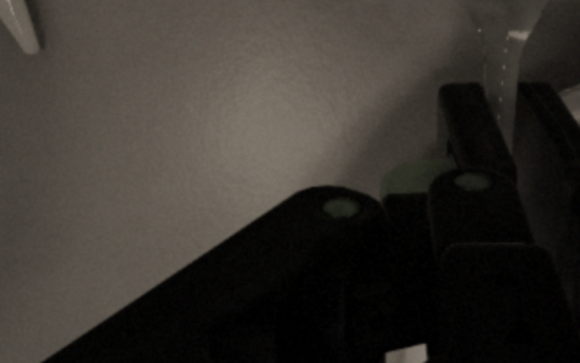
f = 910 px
Point column 435, row 201 is how far from the camera?
Options: 121 millimetres | 208 millimetres
=> 121 millimetres
I need the actual distance from point column 189, row 344 to point column 138, row 335, not the on-screen one.
=> 6 millimetres
Give the depth of point column 138, row 335 relative to the camera.
Options: 194 millimetres | 97 millimetres
=> 97 millimetres
Tell me if point column 488, row 119 is farther away than point column 189, row 344.
Options: No | Yes
=> Yes
Tell me: point column 9, row 23 or point column 469, row 348, which is nearer the camera?
Options: point column 9, row 23 | point column 469, row 348
=> point column 469, row 348
How far off is point column 365, row 238 from point column 488, row 119?
Options: 24 millimetres | 14 millimetres | 8 millimetres | 43 millimetres
=> 43 millimetres
